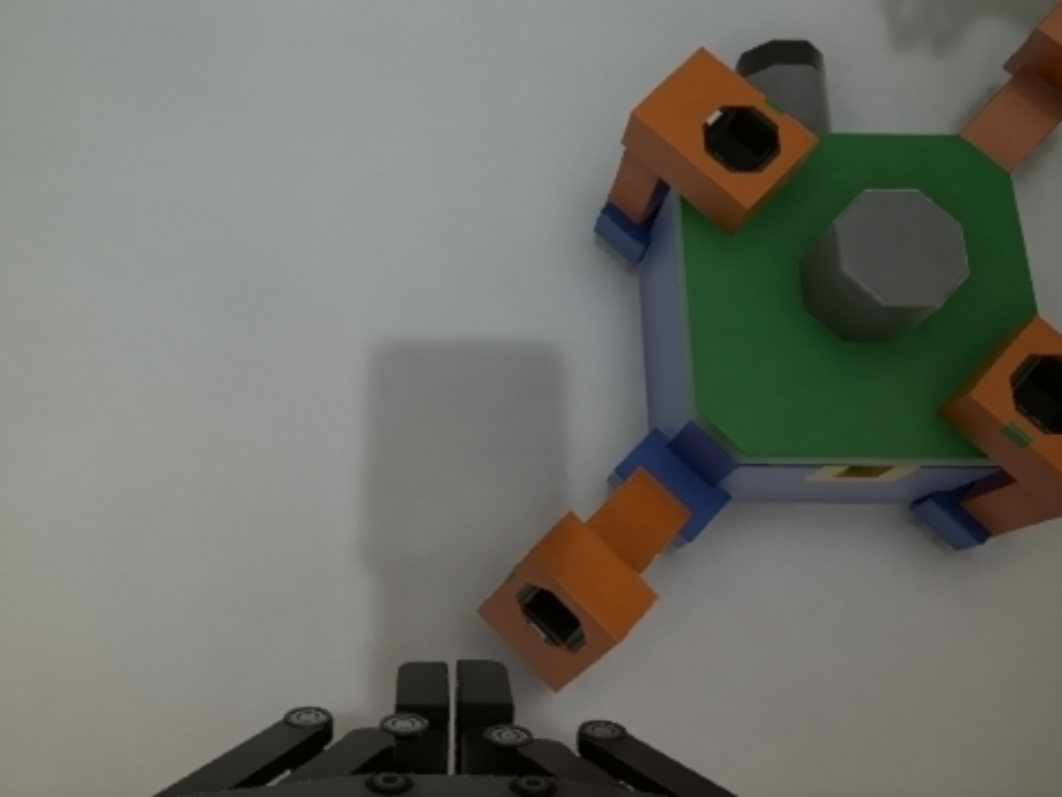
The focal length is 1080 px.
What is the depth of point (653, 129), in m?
0.213
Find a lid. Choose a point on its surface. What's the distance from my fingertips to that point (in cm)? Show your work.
Where the fingertips would meet: at (449, 696), depth ≈ 17.5 cm
Lid: at (847, 329), depth ≈ 20.9 cm
Forward = object depth - fingertip depth = 20.9 - 17.5 = 3.4 cm
Right of the fingertips ≈ 7.7 cm
Down from the fingertips ≈ -5.9 cm
Distance = √(forward² + right² + down²) = √(3.4² + 7.7² + (-5.9)²) = 10.3 cm
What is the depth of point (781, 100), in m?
0.256
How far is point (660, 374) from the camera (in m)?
0.242
